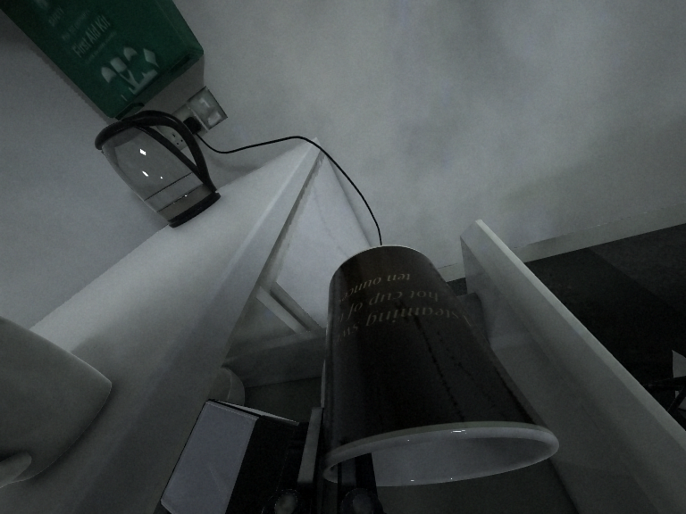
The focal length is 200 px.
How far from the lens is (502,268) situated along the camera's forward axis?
149 mm

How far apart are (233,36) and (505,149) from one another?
34.48 inches

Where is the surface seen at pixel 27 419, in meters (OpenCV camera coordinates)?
(-0.149, 0.077, 0.096)

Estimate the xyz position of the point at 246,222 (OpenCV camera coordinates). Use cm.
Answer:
(-13.5, -4.8, 28.3)

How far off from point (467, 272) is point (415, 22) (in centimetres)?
67.3

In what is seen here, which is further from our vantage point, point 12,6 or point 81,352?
point 12,6

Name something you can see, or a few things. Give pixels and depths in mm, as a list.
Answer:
- clear glass kettle (175,183): 511 mm
- dark brown mug (385,383): 70 mm

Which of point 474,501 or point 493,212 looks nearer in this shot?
point 474,501

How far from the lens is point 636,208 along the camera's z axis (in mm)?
801

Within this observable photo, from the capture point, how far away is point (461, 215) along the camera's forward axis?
0.85 metres

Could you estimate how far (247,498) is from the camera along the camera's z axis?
16.2 cm

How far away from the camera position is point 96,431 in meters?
0.11

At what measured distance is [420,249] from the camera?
97.0 cm

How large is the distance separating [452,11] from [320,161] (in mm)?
492

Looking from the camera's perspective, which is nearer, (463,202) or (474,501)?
(474,501)

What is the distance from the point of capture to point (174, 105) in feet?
2.09

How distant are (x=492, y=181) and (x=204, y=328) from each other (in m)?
0.95

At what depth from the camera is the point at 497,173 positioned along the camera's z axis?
0.73m
